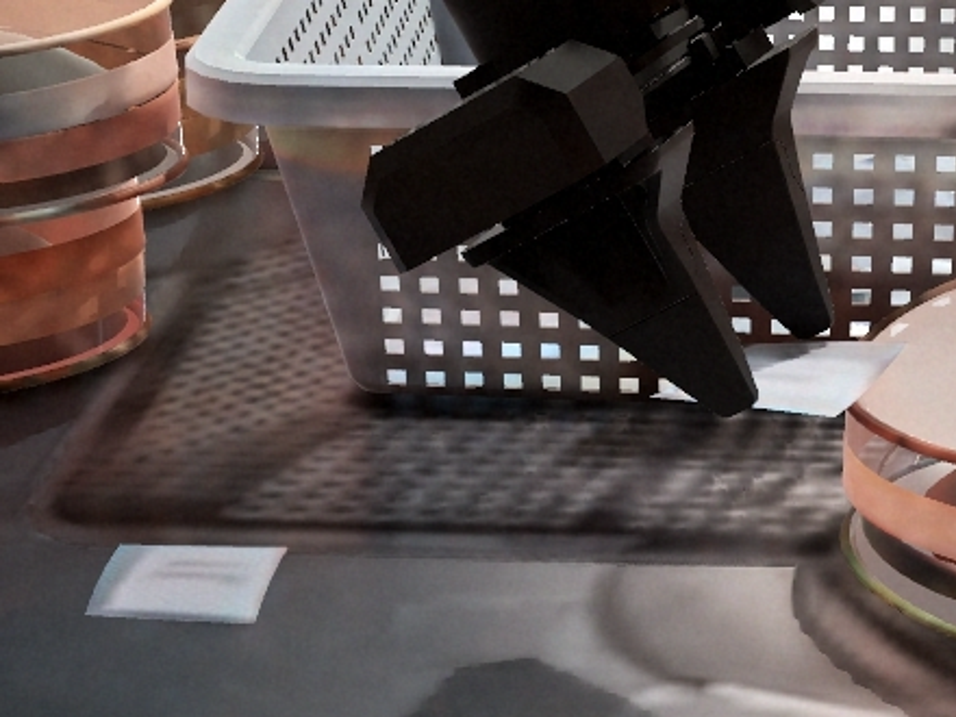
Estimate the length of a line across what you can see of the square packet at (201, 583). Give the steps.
Physical size ≈ 4.9 cm
Opposite edges: (98, 581), (266, 585)
Size in the image = √((266 - 98)² + (585 - 581)²) = 168 px
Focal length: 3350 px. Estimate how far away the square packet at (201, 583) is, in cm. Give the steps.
Distance = focal length × physical size / size in the image = 3350 × 4.9 / 168 = 97.7 cm
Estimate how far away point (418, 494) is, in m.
1.01
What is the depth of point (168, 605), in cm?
93.3
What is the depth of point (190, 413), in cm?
107.3
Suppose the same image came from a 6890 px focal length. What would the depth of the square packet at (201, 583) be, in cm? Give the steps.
Distance = focal length × physical size / size in the image = 6890 × 4.9 / 168 = 201.0 cm
